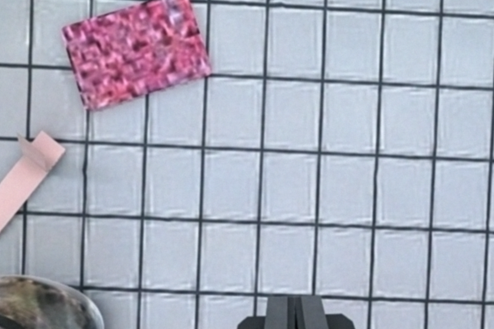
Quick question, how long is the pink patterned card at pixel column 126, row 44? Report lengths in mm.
85 millimeters.
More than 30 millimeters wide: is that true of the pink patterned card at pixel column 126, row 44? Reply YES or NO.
YES.
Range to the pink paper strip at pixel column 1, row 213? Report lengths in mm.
383 millimeters or so.
